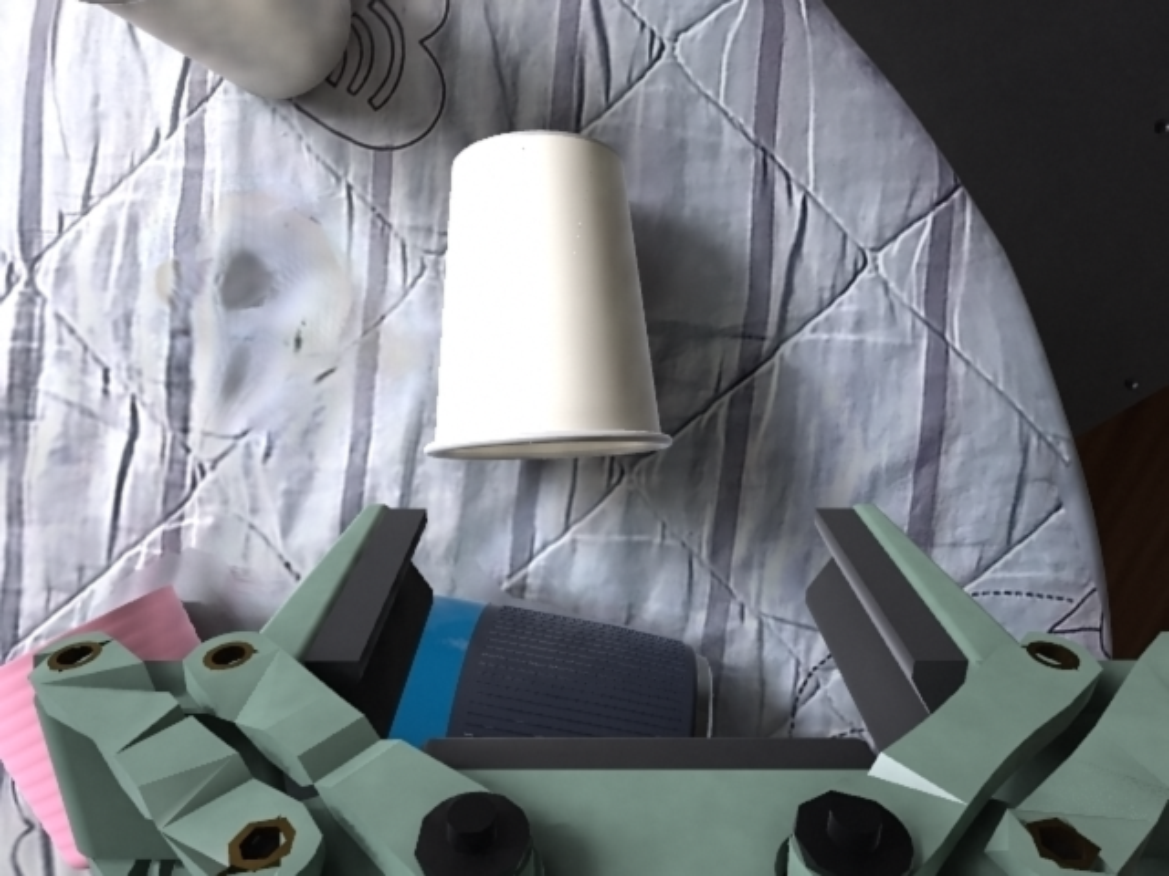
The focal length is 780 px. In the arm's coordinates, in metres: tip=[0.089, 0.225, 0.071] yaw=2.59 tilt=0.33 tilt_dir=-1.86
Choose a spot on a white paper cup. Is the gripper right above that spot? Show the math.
White paper cup: at (526, 302)
Where the gripper would land: (629, 484)
Gap right in the picture ≈ -0.024 m
Gap up in the picture ≈ 0.053 m
Picture right, in the arm's axes = (cos(yaw), sin(yaw)) = (cos(2.59), sin(2.59)) = (-0.852, 0.524)
Picture up, in the arm's axes = (-sin(yaw), cos(yaw)) = (-0.524, -0.852)
Move = gap right × picture right + gap up × picture up = -0.024 × (-0.852, 0.524) + 0.053 × (-0.524, -0.852) = (-0.007, -0.058) m
Target = tip + move = (0.089, 0.225) + (-0.007, -0.058) = (0.082, 0.167) m
Length of the move = √((-0.007)² + (-0.058)²) = 0.058 m
Lined up (within 0.02 m)? 0.058 ≥ 0.02, so no
